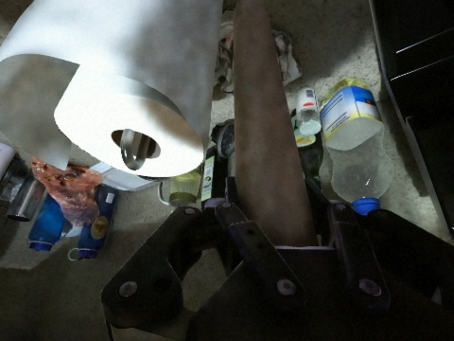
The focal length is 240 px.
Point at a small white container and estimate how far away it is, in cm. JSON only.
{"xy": [305, 94], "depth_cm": 48.8}
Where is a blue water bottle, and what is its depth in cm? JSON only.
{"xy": [47, 224], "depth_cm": 85.2}
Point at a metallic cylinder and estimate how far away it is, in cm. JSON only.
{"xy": [25, 202], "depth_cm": 79.9}
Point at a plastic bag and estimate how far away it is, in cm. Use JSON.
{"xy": [73, 186], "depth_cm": 84.4}
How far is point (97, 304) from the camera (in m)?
0.835
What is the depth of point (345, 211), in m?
0.119
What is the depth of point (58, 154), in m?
0.291
